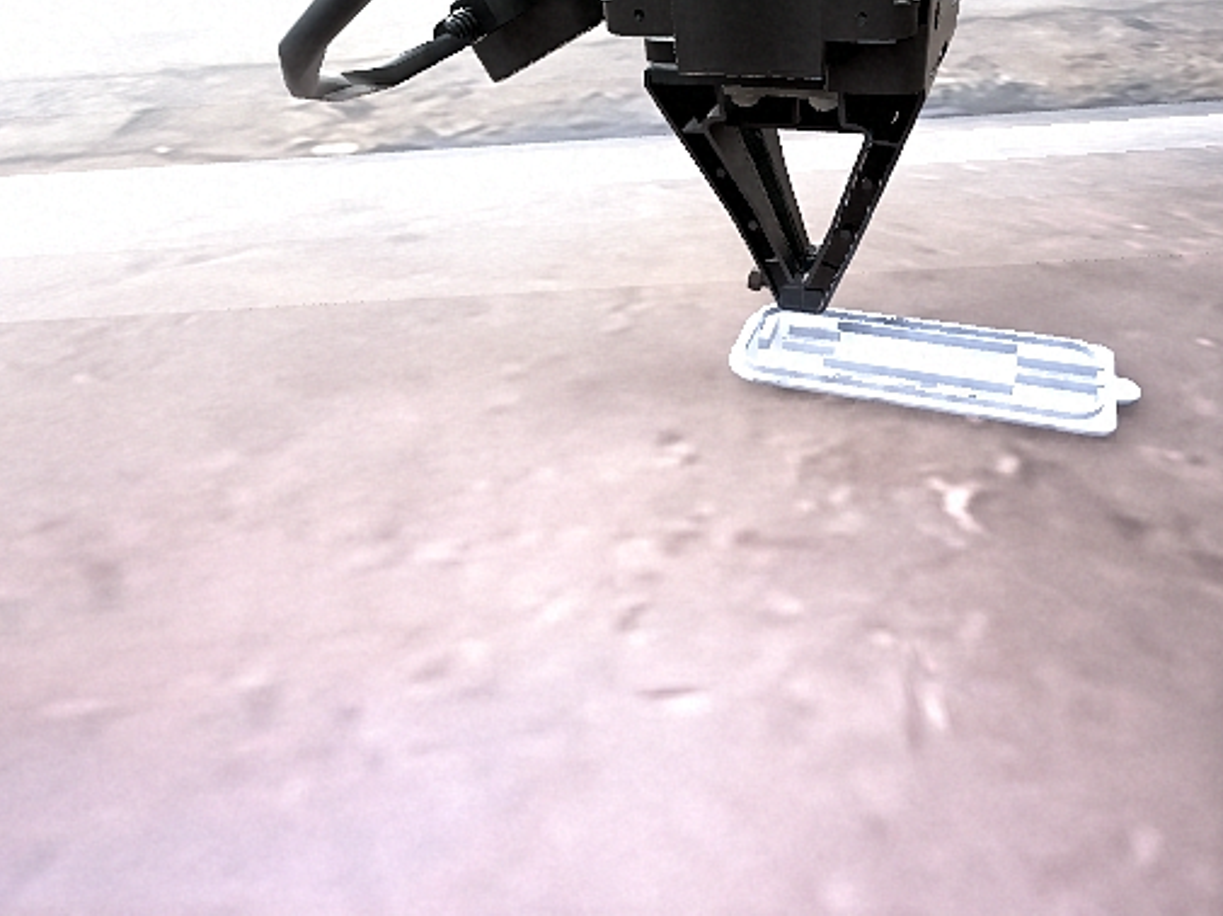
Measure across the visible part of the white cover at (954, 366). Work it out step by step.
Physical size ≈ 11.8 cm
Edges: (741, 333), (1140, 396)
Size in pixels = √((1140 − 741)² + (396 − 333)²) = 404 px
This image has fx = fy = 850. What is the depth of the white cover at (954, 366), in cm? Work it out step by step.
Distance = focal length × physical size ÷ size in pixels = 850 × 11.8 ÷ 404 = 24.8 cm
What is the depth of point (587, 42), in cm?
65.0
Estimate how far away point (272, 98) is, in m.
0.605
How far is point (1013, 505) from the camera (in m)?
0.215
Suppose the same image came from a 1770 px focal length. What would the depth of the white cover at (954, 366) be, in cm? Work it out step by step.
Distance = focal length × physical size ÷ size in pixels = 1770 × 11.8 ÷ 404 = 51.7 cm
